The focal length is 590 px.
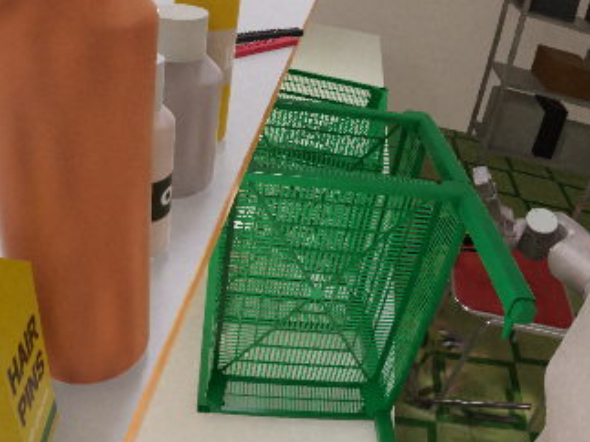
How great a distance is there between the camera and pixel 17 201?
0.464ft

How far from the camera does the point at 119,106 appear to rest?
0.136 metres

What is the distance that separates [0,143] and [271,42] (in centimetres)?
39.4

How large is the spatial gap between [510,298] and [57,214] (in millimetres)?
429

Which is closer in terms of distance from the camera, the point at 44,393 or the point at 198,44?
the point at 44,393

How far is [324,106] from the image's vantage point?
74.8 centimetres

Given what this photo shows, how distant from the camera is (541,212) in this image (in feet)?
3.241

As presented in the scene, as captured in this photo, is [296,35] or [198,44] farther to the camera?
[296,35]

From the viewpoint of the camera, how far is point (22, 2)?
11.7cm

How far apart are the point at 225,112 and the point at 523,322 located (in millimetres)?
318

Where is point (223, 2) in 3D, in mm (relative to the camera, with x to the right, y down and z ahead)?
(-36, -112, 285)

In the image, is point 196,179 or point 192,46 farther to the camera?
point 196,179

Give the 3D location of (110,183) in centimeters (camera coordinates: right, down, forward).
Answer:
(-4.7, -1.0, 14.5)

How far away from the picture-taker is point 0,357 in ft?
0.389

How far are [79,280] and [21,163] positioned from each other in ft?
0.129

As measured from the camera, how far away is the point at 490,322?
1.559 metres

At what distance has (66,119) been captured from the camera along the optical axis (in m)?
0.129
